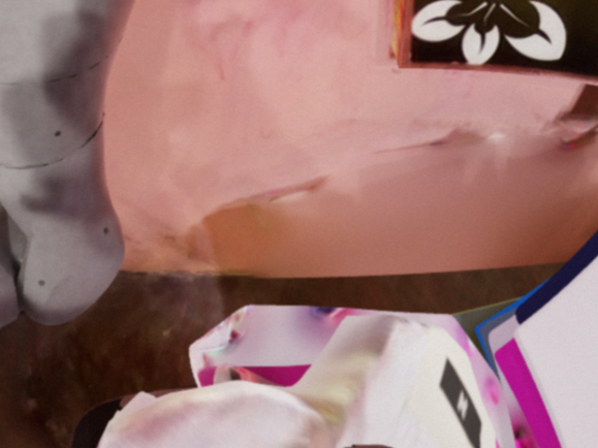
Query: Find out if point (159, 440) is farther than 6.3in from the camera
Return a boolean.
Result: false
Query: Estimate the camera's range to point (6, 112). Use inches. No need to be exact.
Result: 4in
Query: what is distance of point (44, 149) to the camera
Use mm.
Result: 128mm
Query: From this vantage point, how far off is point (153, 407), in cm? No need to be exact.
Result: 10cm
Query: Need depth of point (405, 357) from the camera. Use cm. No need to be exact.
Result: 13cm
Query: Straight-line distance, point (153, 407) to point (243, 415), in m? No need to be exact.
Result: 0.03m
